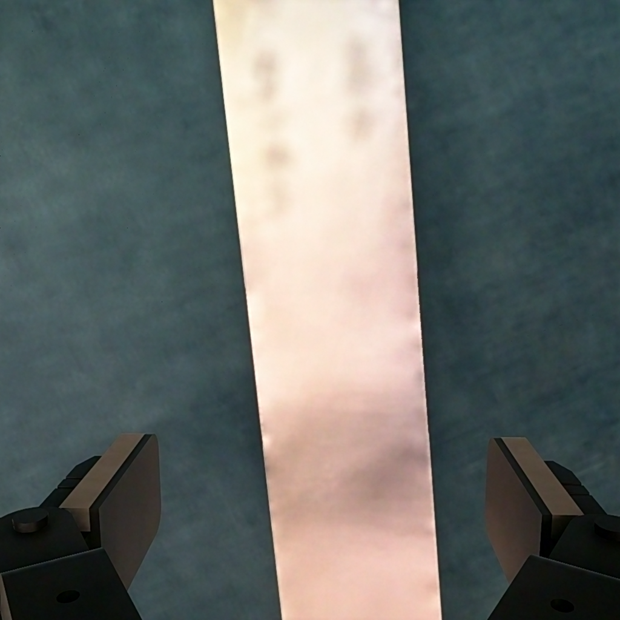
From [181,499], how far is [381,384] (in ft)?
0.281

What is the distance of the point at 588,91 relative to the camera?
0.656 feet

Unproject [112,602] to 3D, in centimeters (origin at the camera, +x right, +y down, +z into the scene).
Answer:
(-2.2, 3.2, 7.7)

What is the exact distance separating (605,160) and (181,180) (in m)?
0.123

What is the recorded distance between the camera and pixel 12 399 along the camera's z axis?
0.216m

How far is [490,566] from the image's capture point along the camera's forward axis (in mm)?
218

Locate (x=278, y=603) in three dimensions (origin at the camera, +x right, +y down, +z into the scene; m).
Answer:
(-0.010, 0.092, 0.222)

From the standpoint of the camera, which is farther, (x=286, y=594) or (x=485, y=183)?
(x=485, y=183)

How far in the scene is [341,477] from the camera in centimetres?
17.3

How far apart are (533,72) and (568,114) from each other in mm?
15

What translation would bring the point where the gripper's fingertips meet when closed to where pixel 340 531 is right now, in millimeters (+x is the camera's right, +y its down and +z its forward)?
(5, 19, 24)

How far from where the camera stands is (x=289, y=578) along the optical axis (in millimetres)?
176

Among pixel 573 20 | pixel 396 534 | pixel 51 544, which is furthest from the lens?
pixel 573 20

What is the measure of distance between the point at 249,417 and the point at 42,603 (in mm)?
138

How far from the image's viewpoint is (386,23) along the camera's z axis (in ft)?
0.523

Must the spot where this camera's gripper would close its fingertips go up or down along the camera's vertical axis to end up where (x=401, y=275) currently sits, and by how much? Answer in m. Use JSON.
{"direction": "up", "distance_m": 0.044}

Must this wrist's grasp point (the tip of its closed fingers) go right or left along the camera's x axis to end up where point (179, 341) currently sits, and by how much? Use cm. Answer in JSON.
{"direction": "left", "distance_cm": 4.2}

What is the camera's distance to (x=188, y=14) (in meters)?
0.201

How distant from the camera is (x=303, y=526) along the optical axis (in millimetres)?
175

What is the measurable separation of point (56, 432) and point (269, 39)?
0.439 ft

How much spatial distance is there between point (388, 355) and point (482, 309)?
2.06 inches

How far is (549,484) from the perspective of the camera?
4.76 inches

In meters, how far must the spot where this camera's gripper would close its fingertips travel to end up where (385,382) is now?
0.031

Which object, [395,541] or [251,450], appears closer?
[395,541]

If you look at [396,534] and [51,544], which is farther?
[396,534]

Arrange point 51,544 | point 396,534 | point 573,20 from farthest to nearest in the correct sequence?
point 573,20
point 396,534
point 51,544

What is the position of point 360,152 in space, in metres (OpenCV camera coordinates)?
(0.012, -0.037, 0.163)
